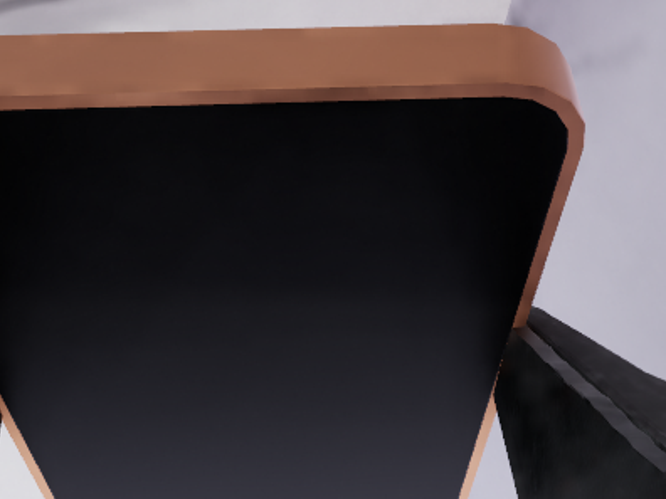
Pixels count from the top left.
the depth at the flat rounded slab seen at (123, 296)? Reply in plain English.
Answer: The flat rounded slab seen at (123, 296) appears at a camera distance of 4.9 inches.
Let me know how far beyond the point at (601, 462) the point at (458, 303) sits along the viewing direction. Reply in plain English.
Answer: Depth-wise, the point at (458, 303) exceeds the point at (601, 462) by 1.0 inches.
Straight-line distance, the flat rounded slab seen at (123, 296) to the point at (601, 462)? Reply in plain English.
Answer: Measured point to point, the flat rounded slab seen at (123, 296) and the point at (601, 462) are 2.4 inches apart.
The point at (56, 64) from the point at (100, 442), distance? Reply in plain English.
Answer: The real-world distance between the point at (56, 64) and the point at (100, 442) is approximately 3.0 inches.
